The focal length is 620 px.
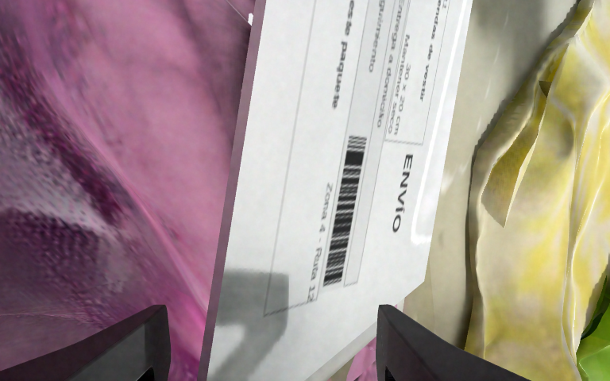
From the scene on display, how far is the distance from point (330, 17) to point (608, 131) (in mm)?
393

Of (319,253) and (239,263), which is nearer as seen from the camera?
(239,263)

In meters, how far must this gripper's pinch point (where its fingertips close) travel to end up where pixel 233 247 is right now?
0.032

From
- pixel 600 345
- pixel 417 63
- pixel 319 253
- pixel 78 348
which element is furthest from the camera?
pixel 600 345

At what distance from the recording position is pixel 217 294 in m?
0.114

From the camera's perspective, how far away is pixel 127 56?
12.5cm

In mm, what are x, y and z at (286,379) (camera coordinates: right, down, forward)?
(-4, 45, 147)

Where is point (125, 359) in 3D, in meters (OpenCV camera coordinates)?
(-0.031, 0.029, 0.106)

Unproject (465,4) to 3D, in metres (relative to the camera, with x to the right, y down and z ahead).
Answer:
(0.050, -0.058, 0.195)

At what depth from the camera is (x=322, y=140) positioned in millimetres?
134

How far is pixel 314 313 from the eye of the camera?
0.498ft

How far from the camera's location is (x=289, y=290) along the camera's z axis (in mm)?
137

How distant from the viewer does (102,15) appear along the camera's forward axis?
0.393 ft

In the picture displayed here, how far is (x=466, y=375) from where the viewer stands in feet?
0.279

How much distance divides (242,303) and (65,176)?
130mm

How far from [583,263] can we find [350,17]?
41.0 cm

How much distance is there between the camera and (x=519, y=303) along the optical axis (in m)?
0.322

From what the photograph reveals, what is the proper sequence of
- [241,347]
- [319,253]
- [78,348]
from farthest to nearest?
[319,253]
[241,347]
[78,348]

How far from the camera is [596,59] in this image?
1.213 feet

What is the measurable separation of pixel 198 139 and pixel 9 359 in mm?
222

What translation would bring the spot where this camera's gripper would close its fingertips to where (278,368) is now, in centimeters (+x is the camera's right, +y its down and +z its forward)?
(0.1, 1.0, 0.5)

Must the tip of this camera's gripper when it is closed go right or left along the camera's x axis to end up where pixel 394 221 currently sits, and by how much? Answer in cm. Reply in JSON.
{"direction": "right", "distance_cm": 3.4}

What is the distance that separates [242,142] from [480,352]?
236mm

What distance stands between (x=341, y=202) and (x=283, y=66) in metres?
0.046

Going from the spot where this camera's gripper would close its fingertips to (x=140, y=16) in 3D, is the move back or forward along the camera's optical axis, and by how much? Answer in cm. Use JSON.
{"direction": "back", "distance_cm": 2.4}

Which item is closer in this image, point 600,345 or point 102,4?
point 102,4

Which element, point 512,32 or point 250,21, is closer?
point 250,21
